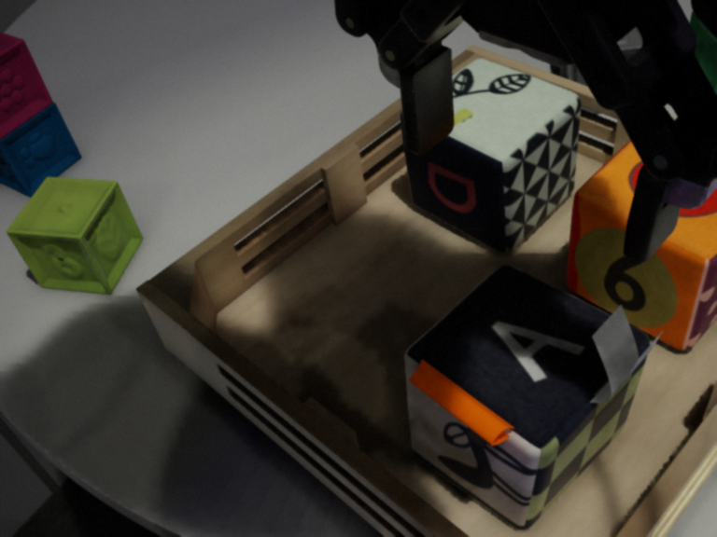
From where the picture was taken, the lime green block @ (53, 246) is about 48.5 centimeters away.
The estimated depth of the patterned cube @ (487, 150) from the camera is 43.2 centimeters.
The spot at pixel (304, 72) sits 66.3 centimeters from the camera.
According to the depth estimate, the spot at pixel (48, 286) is 51.7 centimeters from the camera.
